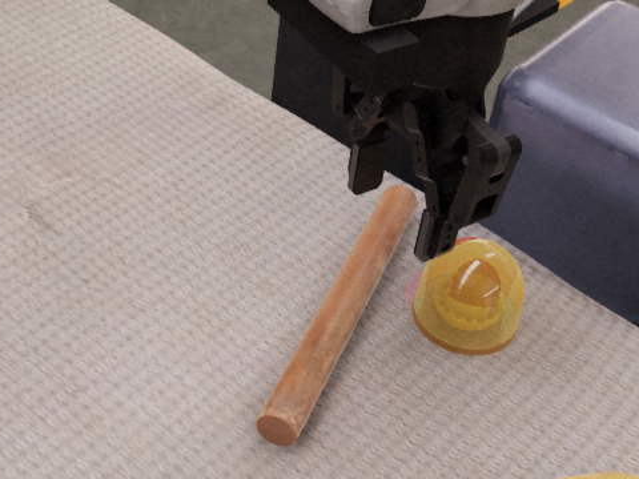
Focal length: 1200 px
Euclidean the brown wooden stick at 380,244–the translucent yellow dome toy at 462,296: 8.1 centimetres
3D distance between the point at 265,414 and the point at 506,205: 41.8 centimetres
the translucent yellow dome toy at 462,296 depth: 76.1 centimetres
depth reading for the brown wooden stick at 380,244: 81.6 centimetres
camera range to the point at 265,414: 69.8 centimetres
